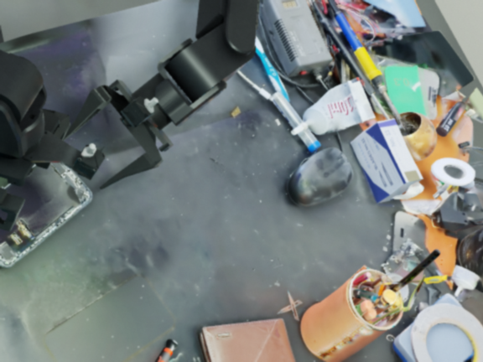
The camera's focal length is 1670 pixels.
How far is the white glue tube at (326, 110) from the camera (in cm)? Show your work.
Real size ≈ 5.2 cm
Edges: (321, 97), (335, 131)
Apparent size = √((335 − 321)² + (131 − 97)²) = 37 px
Distance from the camera = focal length × real size / apparent size = 1670 × 5.2 / 37 = 234.7 cm
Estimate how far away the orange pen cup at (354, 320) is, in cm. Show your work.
Real size ≈ 7.9 cm
Edges: (332, 292), (371, 341)
Apparent size = √((371 − 332)² + (341 − 292)²) = 63 px
Distance from the camera = focal length × real size / apparent size = 1670 × 7.9 / 63 = 209.4 cm
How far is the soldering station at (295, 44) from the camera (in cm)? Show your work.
Real size ≈ 6.8 cm
Edges: (276, 53), (320, 33)
Apparent size = √((320 − 276)² + (53 − 33)²) = 48 px
Distance from the camera = focal length × real size / apparent size = 1670 × 6.8 / 48 = 236.6 cm
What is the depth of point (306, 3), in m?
2.34
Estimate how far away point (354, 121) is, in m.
2.33
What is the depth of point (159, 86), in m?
2.02
